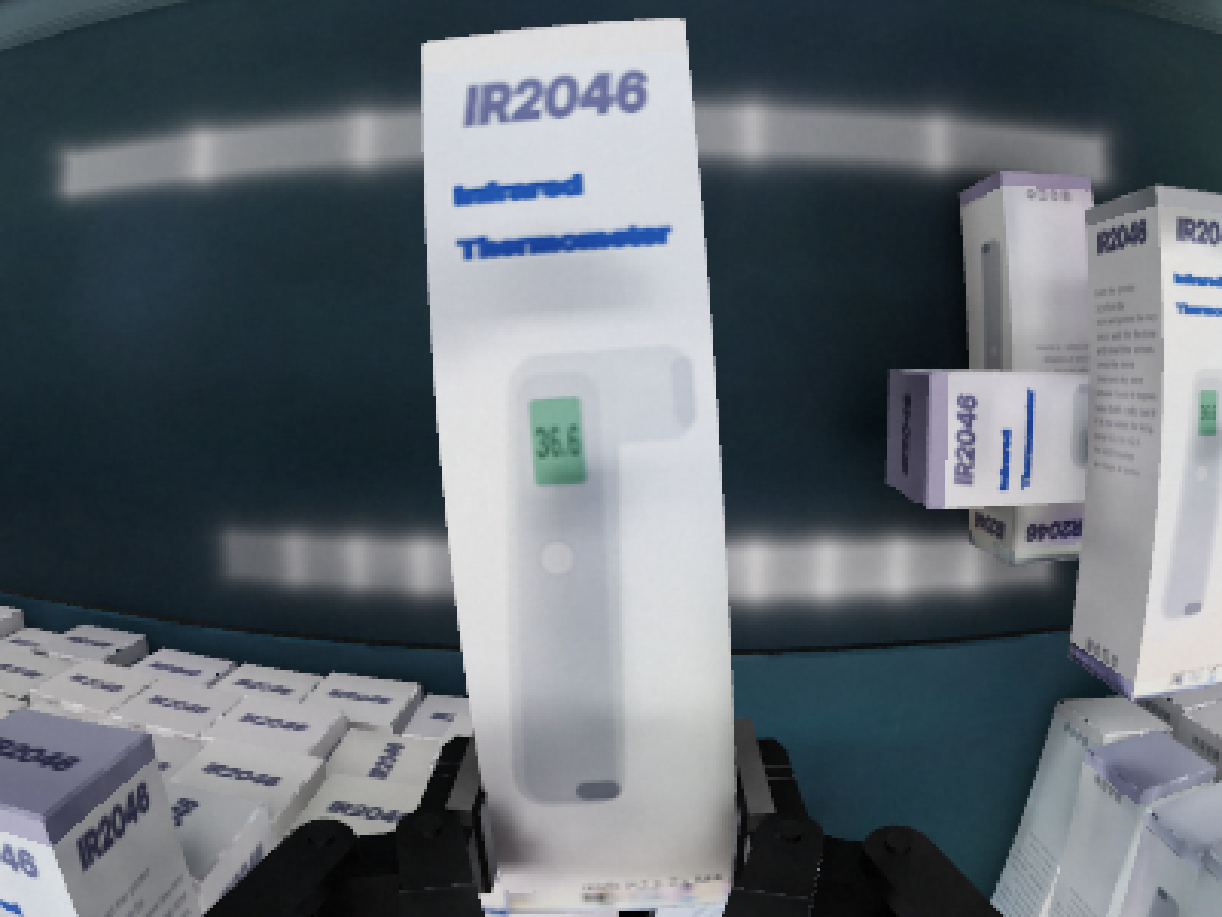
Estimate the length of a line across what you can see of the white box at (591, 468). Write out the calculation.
Actual size ≈ 4.7 cm
Opposite edges: (442, 479), (718, 459)
Size in pixels = √((718 − 442)² + (479 − 459)²) = 277 px
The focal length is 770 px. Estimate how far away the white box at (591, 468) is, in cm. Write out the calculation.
Distance = focal length × actual size ÷ size in pixels = 770 × 4.7 ÷ 277 = 13.1 cm
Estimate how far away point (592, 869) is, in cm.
13.1
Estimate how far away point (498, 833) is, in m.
0.130
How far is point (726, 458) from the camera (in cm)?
35.0
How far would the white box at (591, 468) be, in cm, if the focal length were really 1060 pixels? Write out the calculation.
Distance = focal length × actual size ÷ size in pixels = 1060 × 4.7 ÷ 277 = 18.0 cm
